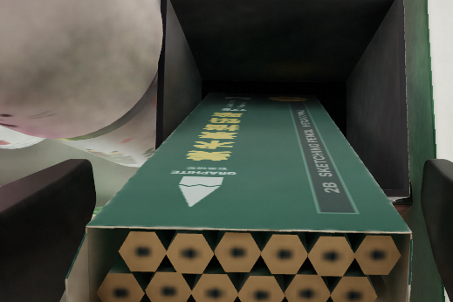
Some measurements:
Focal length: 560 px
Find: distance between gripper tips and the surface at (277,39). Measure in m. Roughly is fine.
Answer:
Roughly 0.10 m
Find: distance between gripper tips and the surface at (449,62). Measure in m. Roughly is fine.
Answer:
Roughly 0.13 m
